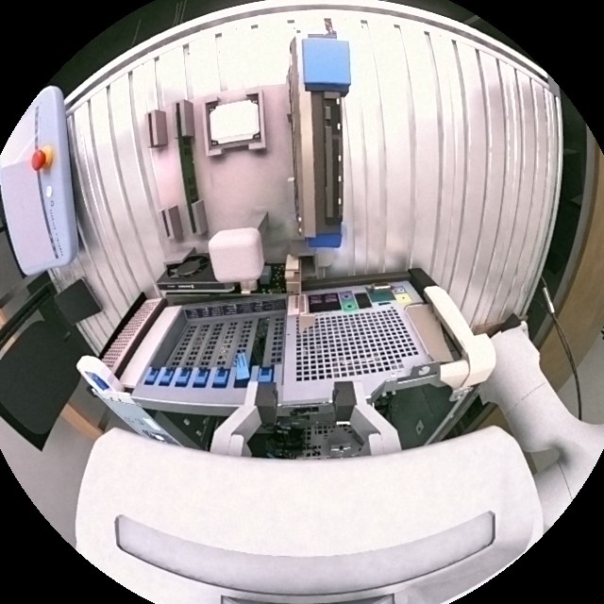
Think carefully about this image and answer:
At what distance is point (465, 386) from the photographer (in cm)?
16.3

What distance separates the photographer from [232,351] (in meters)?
0.24

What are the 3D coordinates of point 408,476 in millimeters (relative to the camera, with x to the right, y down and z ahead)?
(39, 64, 62)

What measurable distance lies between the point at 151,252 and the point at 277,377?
0.791 feet

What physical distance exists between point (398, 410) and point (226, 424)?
1.354 feet

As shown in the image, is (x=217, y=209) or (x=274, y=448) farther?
(x=274, y=448)

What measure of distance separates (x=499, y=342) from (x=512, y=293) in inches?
3.80

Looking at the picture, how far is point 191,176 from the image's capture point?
0.658 feet

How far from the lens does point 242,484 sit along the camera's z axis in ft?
0.20

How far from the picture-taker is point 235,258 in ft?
0.42

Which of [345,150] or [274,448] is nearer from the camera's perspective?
[345,150]

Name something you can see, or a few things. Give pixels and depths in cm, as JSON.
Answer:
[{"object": "hard drive", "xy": [307, 75], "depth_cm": 6.1}, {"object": "teach pendant", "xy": [46, 250], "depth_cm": 20.2}, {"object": "cpu", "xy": [241, 124], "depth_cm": 17.5}, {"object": "black slab", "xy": [77, 310], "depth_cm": 30.7}, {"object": "green ram stick", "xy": [186, 162], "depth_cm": 18.6}]

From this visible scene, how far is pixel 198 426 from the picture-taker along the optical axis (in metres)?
0.28

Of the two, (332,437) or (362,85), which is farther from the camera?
(332,437)

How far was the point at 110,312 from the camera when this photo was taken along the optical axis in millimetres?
323

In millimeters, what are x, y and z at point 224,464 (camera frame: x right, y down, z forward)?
(-29, 61, 68)

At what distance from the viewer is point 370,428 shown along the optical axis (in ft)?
0.31

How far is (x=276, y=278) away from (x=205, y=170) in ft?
0.48
